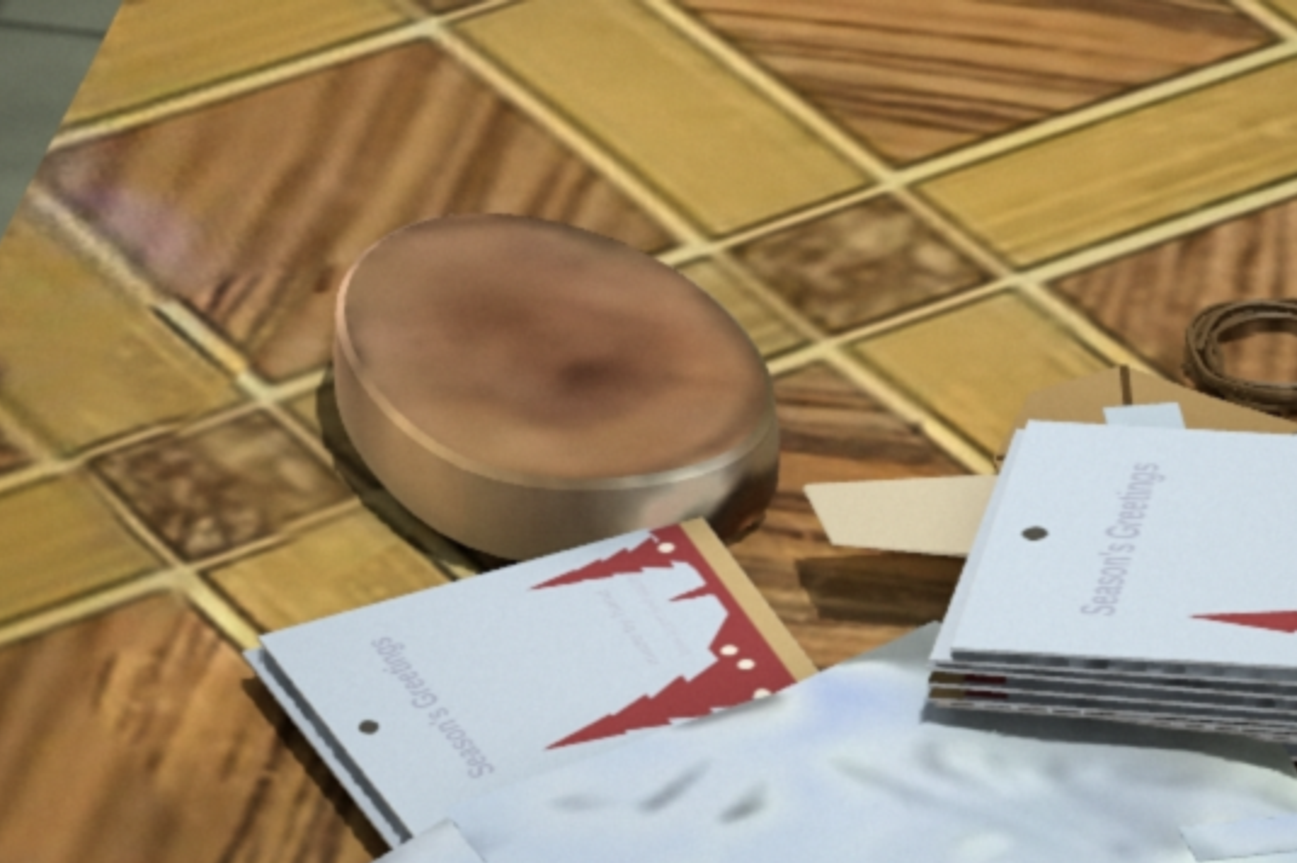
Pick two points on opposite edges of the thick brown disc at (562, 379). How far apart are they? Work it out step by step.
Real size ~ 7.2 cm
Edges: (337, 405), (763, 357)
Size in pixels = sqrt((763 - 337)**2 + (405 - 357)**2) = 429 px
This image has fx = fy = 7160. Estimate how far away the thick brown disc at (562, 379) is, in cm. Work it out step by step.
Distance = focal length * real size / size in pixels = 7160 * 7.2 / 429 = 120.2 cm
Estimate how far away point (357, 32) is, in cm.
131.5
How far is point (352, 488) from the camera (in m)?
1.195
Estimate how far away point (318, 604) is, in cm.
116.7
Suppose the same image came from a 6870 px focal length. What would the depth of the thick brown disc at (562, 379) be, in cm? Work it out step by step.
Distance = focal length * real size / size in pixels = 6870 * 7.2 / 429 = 115.3 cm
